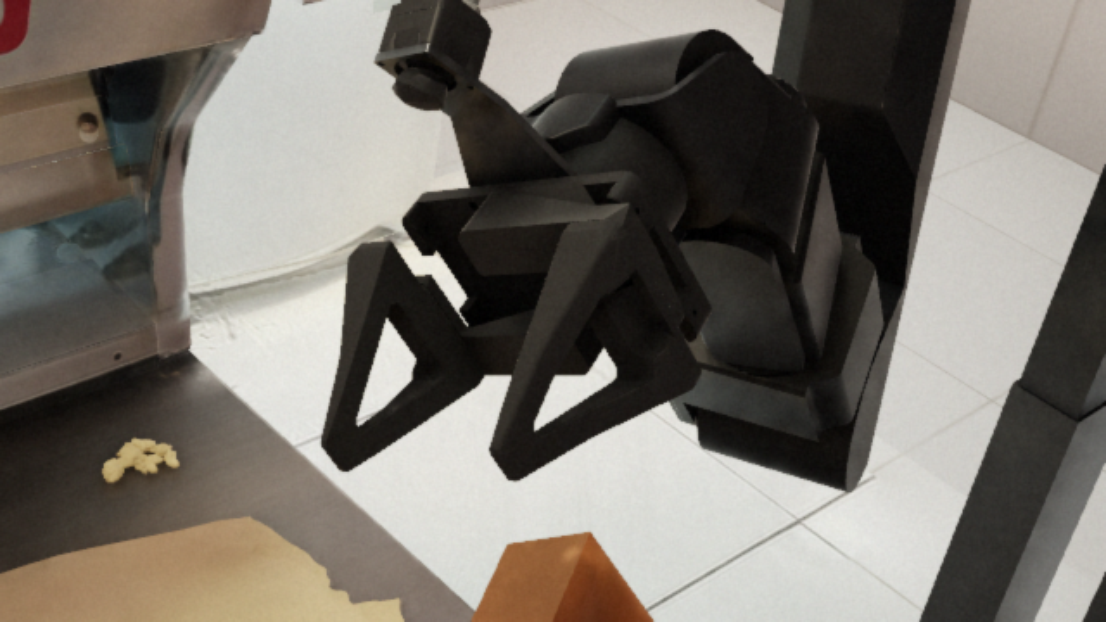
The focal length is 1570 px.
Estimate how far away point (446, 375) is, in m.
0.566
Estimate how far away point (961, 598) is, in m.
1.003
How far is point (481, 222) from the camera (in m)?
0.526
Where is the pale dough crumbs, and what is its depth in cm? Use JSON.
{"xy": [118, 467], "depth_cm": 81.1}
